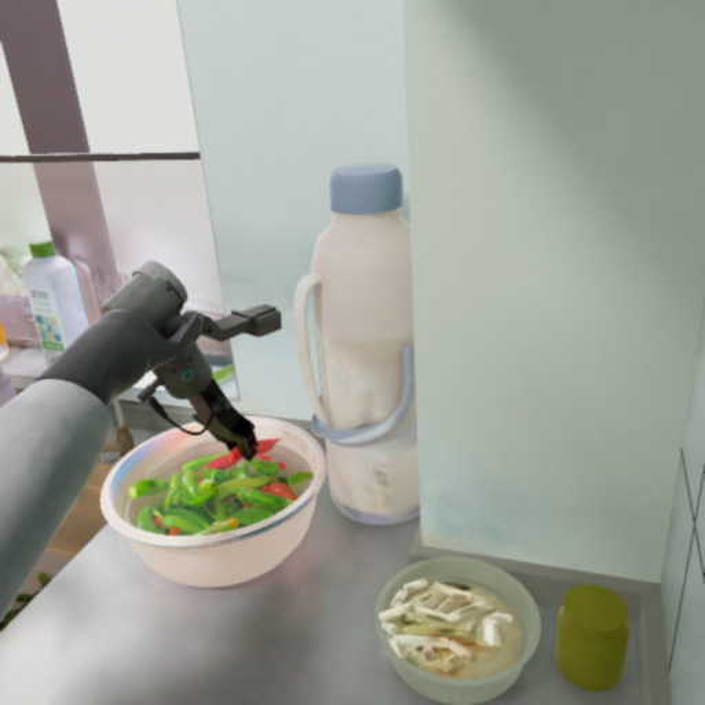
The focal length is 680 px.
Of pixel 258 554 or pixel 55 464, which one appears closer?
pixel 55 464

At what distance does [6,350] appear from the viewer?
4.335 feet

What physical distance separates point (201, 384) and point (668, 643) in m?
0.539

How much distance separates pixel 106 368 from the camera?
59.0 centimetres

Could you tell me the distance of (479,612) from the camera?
73.4 centimetres

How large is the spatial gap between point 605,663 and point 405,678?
7.60 inches

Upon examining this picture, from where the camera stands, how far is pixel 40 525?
0.477 m

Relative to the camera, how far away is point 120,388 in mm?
613

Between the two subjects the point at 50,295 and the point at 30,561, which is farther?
the point at 50,295

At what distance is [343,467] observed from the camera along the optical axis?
895mm

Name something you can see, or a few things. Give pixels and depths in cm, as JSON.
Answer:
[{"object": "olive-yellow jar", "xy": [601, 664], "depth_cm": 64.9}, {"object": "whitish round bowl", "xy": [517, 605], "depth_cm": 74.1}]

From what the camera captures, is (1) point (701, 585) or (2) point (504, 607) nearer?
(1) point (701, 585)

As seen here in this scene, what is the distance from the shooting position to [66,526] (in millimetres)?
1191

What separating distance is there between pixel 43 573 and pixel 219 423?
571 mm

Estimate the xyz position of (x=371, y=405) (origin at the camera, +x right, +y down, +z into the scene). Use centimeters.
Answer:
(2.3, 6.5, 83.5)

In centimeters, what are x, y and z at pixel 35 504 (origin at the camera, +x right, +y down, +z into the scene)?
(-22.1, 10.6, 47.5)

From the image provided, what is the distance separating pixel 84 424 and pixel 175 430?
0.444 metres

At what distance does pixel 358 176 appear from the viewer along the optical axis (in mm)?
756
